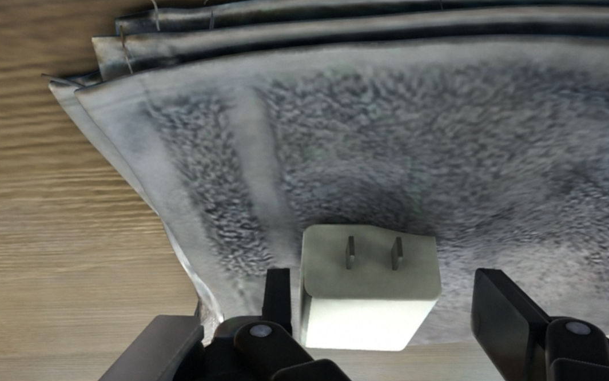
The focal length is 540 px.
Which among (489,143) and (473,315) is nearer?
(489,143)

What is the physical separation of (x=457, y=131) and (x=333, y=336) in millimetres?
84

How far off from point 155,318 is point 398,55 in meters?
0.074

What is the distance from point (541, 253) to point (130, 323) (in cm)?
21.6

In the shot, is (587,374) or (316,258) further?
(316,258)

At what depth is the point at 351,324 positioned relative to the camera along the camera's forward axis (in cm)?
16.1

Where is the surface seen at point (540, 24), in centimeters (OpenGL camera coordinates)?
(4.4, 3.1, -10.2)

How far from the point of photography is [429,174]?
0.128m

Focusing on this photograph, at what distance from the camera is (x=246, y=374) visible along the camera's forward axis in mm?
113

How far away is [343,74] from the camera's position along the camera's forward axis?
10.7 cm

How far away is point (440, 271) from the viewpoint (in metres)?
0.181

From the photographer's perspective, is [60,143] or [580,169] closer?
[580,169]

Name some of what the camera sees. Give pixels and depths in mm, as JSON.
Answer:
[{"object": "white charger", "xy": [366, 273], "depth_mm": 147}]

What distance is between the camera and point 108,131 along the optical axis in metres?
0.119

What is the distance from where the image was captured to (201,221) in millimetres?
156

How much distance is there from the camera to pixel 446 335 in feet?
0.733

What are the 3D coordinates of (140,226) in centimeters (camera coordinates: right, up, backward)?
(-6.2, -1.4, -20.0)

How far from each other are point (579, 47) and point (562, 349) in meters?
0.062
